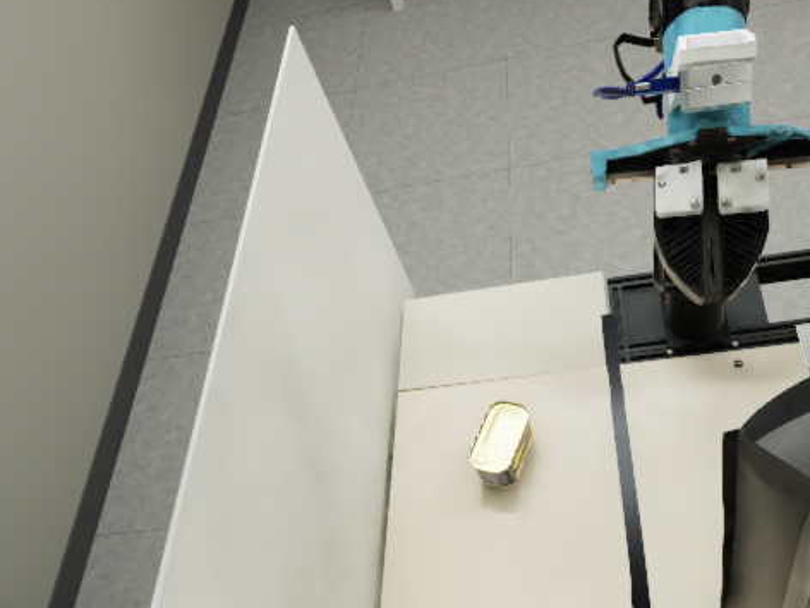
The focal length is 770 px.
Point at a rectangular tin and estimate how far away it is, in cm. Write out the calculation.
Location: (503, 450)
Edges: (487, 484), (517, 403)
Apparent size = sqrt((517 - 487)**2 + (484 - 403)**2) = 86 px
Actual size ~ 10.8 cm
Distance = focal length * actual size / apparent size = 770 * 10.8 / 86 = 96.7 cm
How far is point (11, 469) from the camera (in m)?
1.911
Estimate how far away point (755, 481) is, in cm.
52.4
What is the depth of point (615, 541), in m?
0.907
